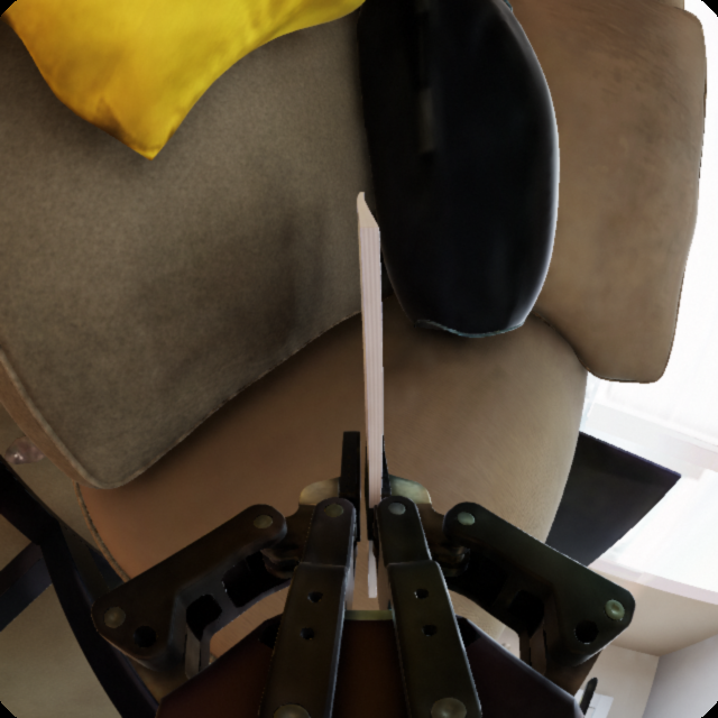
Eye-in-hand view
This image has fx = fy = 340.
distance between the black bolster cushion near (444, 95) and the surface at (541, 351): 35.3 cm.
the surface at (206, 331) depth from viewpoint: 23.0 cm.
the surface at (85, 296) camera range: 15.1 cm.
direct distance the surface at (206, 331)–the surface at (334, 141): 21.4 cm.
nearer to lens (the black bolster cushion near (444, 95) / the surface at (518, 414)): The black bolster cushion near (444, 95).
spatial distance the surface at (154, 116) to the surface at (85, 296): 10.7 cm.
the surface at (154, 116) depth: 11.8 cm.
